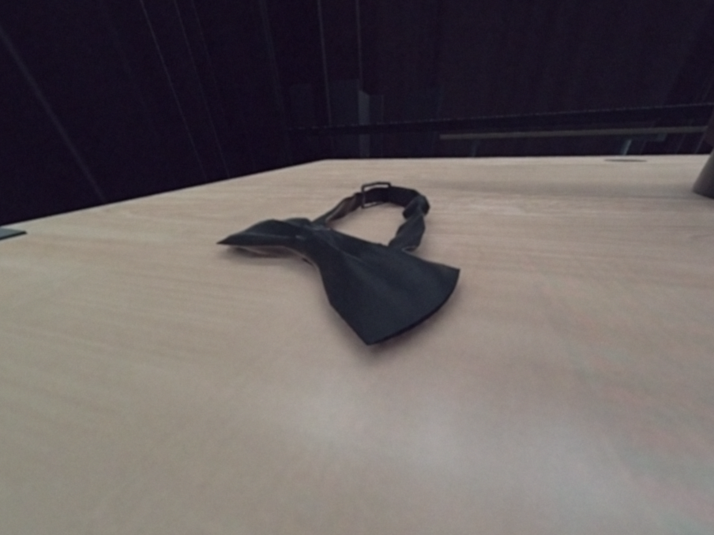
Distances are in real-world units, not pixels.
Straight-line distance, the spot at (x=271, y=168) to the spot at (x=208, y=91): 45.4 centimeters.
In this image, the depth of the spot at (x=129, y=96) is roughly 90.8 centimeters.
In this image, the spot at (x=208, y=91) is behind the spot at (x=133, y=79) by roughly 26.9 centimeters.
